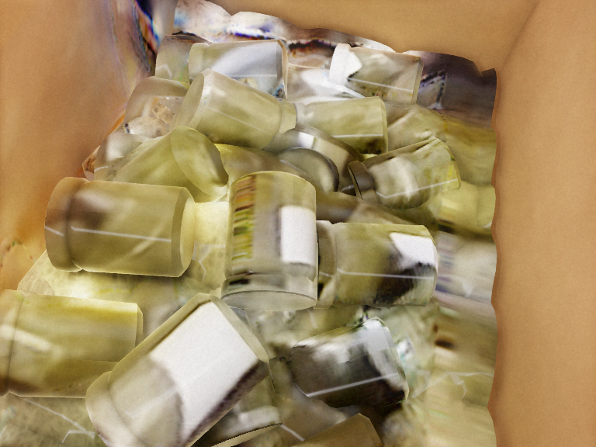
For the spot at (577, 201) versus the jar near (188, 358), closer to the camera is the jar near (188, 358).
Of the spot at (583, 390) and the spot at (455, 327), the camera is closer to the spot at (583, 390).
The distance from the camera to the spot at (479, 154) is 26.0 inches.
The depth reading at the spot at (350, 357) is 19.6 inches.
